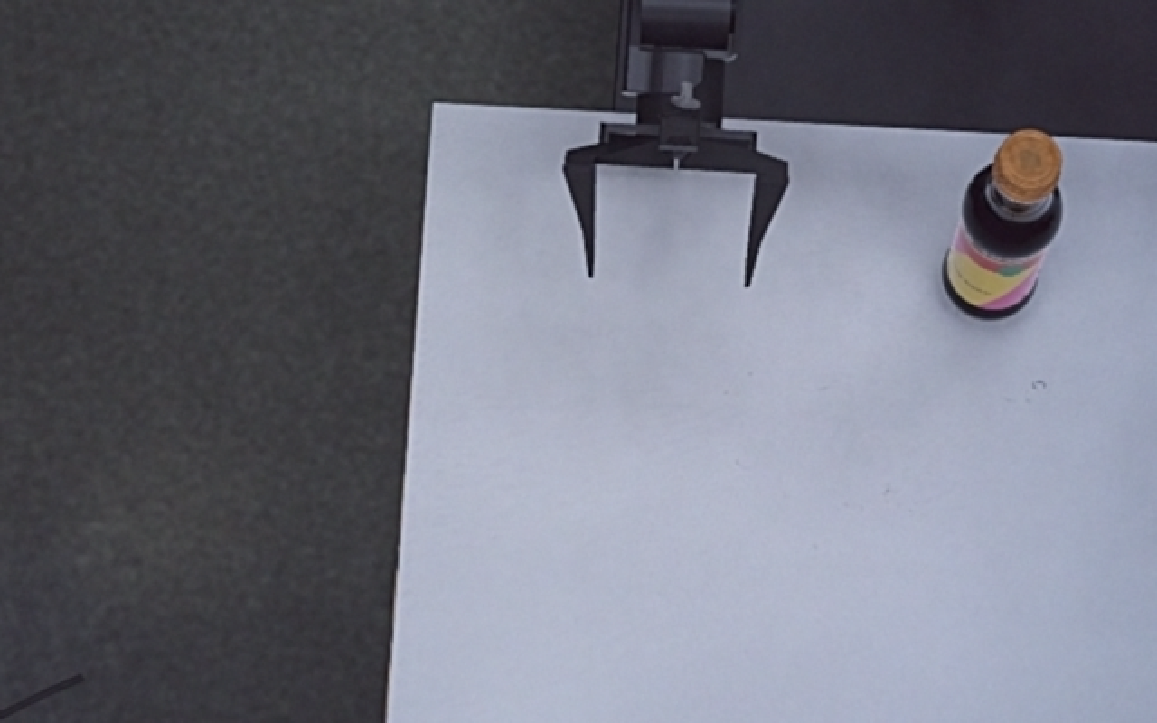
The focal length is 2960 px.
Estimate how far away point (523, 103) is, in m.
2.826
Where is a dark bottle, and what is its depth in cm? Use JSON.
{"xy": [980, 261], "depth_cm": 194.5}
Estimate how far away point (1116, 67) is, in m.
2.567
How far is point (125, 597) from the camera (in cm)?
268.7
